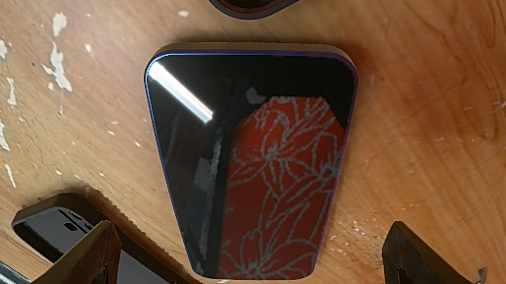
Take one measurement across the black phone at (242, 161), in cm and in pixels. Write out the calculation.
Actual size ≈ 7.1 cm
Edge pixels: (160, 161), (342, 161)
Size in the image = 342 - 160 = 182 px
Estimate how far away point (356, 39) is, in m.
0.110
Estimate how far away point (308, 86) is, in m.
0.106
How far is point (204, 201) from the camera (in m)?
0.136
